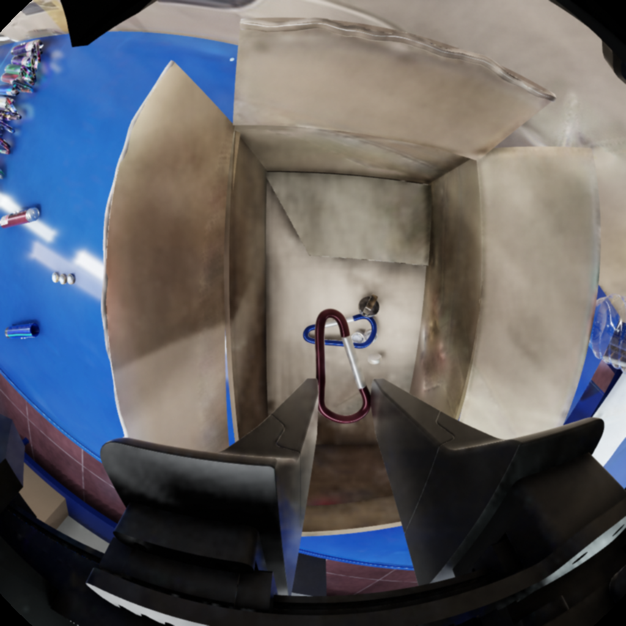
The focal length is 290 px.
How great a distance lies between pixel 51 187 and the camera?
159 mm

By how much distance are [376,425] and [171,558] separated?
7.8cm

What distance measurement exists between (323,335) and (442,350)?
0.263ft

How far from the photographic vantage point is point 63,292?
18.0cm

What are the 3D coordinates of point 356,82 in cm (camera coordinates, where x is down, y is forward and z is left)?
(-6.9, 6.7, -1.3)

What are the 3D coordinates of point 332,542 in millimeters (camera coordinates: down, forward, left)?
(241, 237, -20)

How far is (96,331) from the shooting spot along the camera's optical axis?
187 mm

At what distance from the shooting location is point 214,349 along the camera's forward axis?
0.112 m

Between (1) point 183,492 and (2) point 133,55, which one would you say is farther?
(2) point 133,55

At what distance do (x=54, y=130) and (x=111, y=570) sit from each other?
1.013 feet

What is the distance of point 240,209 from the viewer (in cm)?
11.5

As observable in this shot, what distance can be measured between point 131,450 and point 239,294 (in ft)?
0.315

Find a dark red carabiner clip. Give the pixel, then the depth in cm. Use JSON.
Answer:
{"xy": [345, 419], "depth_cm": 10.7}

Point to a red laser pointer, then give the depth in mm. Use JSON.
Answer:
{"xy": [13, 219], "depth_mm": 151}

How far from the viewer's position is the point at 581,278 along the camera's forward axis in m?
0.078

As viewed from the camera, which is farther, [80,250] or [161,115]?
[80,250]

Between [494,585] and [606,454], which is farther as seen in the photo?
[606,454]

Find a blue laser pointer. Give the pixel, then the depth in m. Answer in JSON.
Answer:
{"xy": [17, 333], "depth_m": 0.176}

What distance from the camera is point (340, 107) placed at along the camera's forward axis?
80 mm

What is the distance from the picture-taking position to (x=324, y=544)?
9.39 inches
